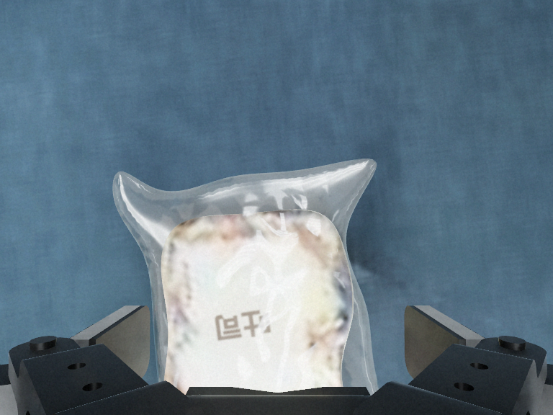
[request] What's the planar correction from the current tool axis to the spot at pixel 329,95? Measure in cm.
[reply] Depth aside, aligning with the spot at pixel 329,95 needs a move of 2.5 centimeters to the right and 9.7 centimeters up.
[request] Determine which is closer to the fingertips between the spot at pixel 24,32 and the spot at pixel 448,271.
[reply] In the comparison of the spot at pixel 24,32 and the spot at pixel 448,271, the gripper's nearest is the spot at pixel 448,271.
[request] Quick check: fingertips to the spot at pixel 329,95, along the approach axis, how far? Measure in cm.
[reply] Measured along the approach axis, the fingertips are short of the spot at pixel 329,95 by 4.2 centimeters.
